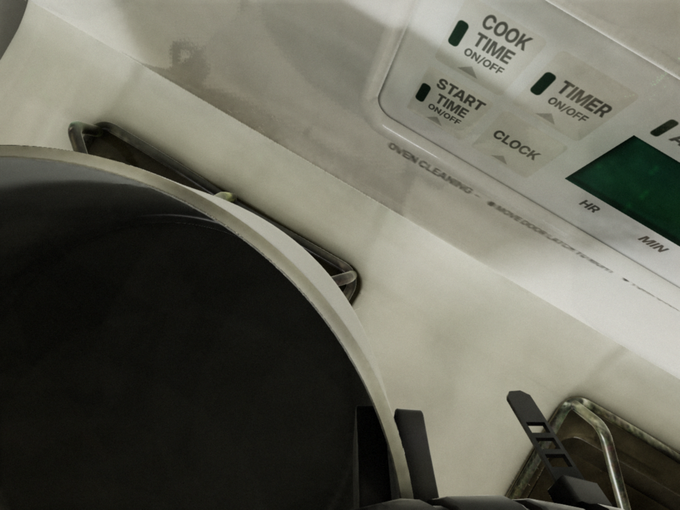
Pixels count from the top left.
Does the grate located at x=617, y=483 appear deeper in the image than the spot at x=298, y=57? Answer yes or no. yes
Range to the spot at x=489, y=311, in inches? 12.1
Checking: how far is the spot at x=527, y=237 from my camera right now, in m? 0.136
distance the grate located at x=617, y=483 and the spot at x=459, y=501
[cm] 27.8
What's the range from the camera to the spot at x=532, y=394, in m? 0.308
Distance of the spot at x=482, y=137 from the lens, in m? 0.112
